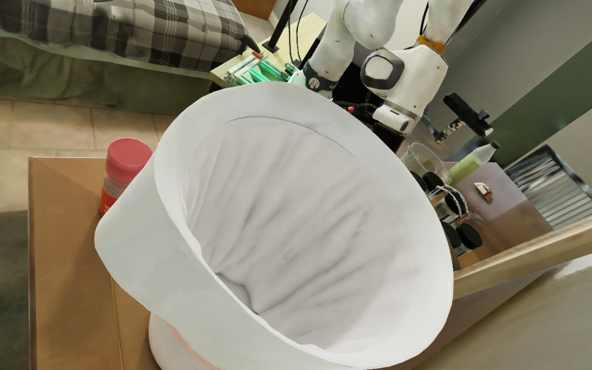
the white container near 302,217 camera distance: 38.6 cm
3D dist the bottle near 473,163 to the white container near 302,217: 88.8 cm
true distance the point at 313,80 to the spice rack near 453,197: 60.9 cm
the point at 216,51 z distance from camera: 158.9 cm
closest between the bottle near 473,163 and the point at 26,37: the bottle near 473,163
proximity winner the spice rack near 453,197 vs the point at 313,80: the spice rack near 453,197
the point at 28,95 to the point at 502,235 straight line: 213.7 cm
